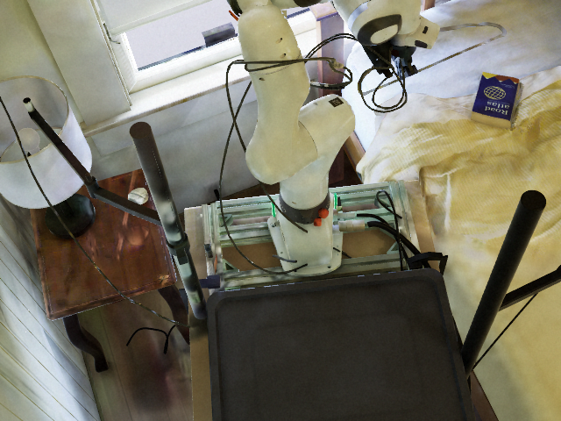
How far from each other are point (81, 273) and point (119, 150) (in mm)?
448

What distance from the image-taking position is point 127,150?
253.0 cm

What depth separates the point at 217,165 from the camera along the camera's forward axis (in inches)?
109.71

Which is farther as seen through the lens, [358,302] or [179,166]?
[179,166]

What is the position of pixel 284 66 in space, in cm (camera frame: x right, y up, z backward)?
(0.7, 27.2, -148.3)

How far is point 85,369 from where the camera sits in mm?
2649

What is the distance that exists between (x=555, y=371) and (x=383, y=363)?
1.404ft

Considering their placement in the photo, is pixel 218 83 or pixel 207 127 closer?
pixel 218 83

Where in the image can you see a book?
[494, 104]

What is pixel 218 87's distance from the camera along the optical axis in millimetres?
2378

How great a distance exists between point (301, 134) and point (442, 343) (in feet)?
1.688

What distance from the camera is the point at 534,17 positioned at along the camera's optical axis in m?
2.295

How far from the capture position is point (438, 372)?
5.187ft

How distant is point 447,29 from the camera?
2.129 metres

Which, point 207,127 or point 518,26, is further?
point 207,127

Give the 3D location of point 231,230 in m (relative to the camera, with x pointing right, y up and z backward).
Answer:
(-0.119, -0.048, -1.925)

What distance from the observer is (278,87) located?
4.936 feet

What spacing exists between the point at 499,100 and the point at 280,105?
811 millimetres
